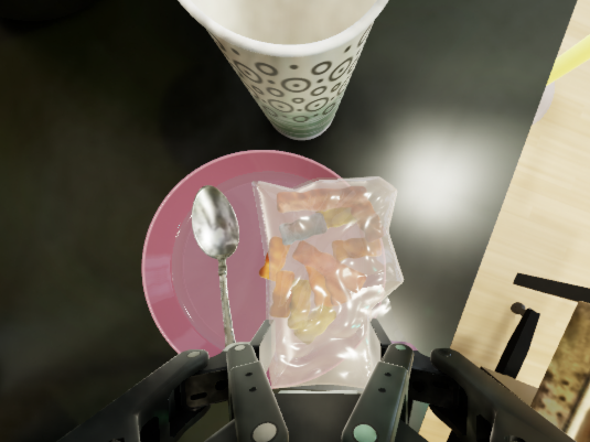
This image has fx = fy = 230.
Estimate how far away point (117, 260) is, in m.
0.193
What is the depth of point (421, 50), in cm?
19.3
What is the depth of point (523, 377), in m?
1.015
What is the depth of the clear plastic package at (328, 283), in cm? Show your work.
True span ≈ 8.7 cm
Opposite edges: (265, 289), (403, 278)
Span in pixels = √((403 − 265)² + (289 − 278)²) = 138 px
Depth = focal length × true span / span in pixels = 230 × 8.7 / 138 = 14.5 cm
